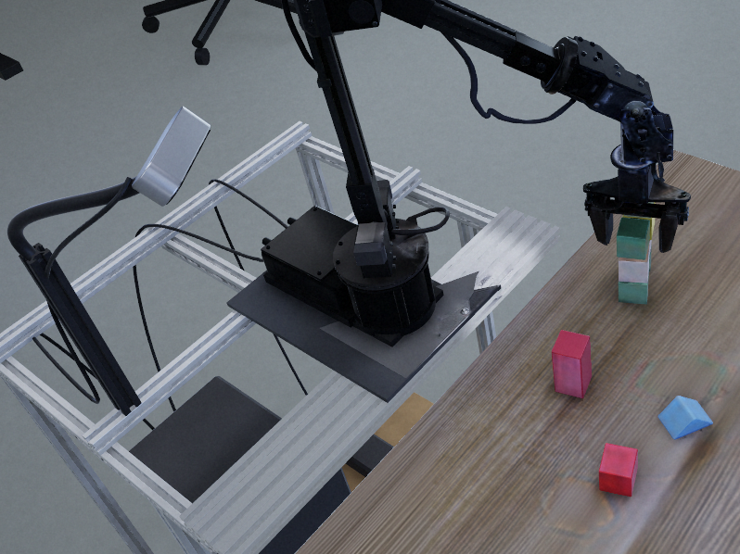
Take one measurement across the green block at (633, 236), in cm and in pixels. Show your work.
Real size ~ 4.0 cm
Edge pixels: (631, 258), (635, 218)
Size in pixels = sqrt((635 - 631)**2 + (258 - 218)**2) = 40 px
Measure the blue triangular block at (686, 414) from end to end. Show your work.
Real size ~ 4.1 cm
Edge pixels: (666, 429), (701, 405)
Size in pixels = sqrt((701 - 666)**2 + (429 - 405)**2) = 42 px
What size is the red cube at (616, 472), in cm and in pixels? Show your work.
Real size ~ 4.0 cm
Edge pixels: (613, 492), (622, 446)
Size in pixels = sqrt((622 - 613)**2 + (492 - 446)**2) = 47 px
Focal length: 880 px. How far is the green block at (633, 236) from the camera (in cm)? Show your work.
Depth = focal length * real size / size in pixels = 880 * 4.0 / 40 = 88.0 cm
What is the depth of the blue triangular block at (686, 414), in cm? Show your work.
Depth = focal length * real size / size in pixels = 880 * 4.1 / 42 = 85.9 cm
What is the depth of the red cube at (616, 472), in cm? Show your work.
Depth = focal length * real size / size in pixels = 880 * 4.0 / 47 = 74.9 cm
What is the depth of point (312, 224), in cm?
99.0
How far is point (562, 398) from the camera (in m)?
0.85
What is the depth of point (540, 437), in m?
0.82
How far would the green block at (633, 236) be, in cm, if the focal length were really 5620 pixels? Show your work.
Depth = focal length * real size / size in pixels = 5620 * 4.0 / 40 = 562.0 cm
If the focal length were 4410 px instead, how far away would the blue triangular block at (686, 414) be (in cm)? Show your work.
Depth = focal length * real size / size in pixels = 4410 * 4.1 / 42 = 430.5 cm
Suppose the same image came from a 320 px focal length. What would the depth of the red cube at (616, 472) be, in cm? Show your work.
Depth = focal length * real size / size in pixels = 320 * 4.0 / 47 = 27.2 cm
